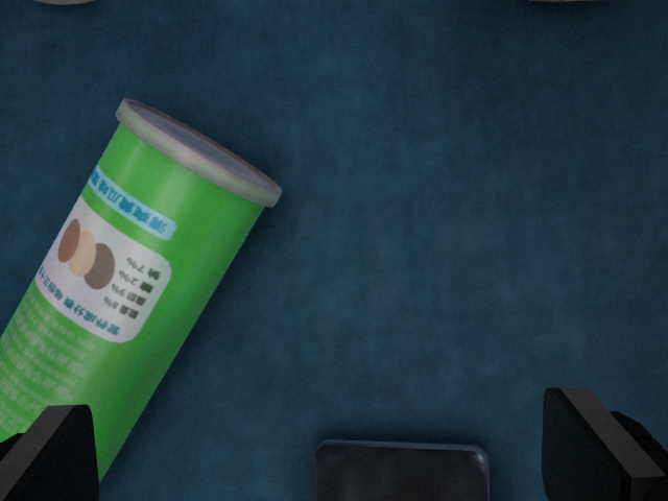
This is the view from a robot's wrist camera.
depth of the surface at column 184, row 208 = 0.280 m.
the surface at column 15, row 378 camera distance = 0.292 m.
nearest to cam (the surface at column 593, row 446|the surface at column 114, row 308) = The surface at column 593, row 446.
